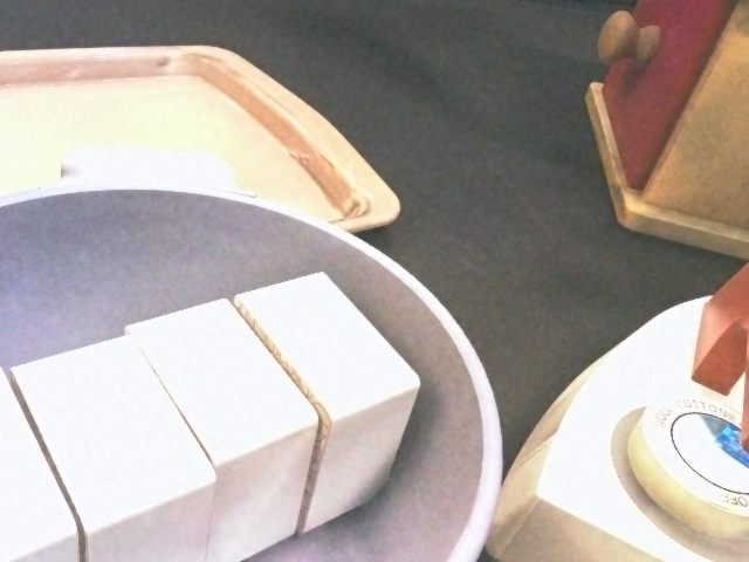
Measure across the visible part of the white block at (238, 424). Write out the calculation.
Real span ≈ 5.1 cm
Opposite edges: (196, 306), (281, 540)
Span in the image = √((281 − 196)² + (540 − 306)²) = 249 px
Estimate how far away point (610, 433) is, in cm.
18.2
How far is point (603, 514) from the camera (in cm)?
16.2
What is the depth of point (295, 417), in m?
0.134
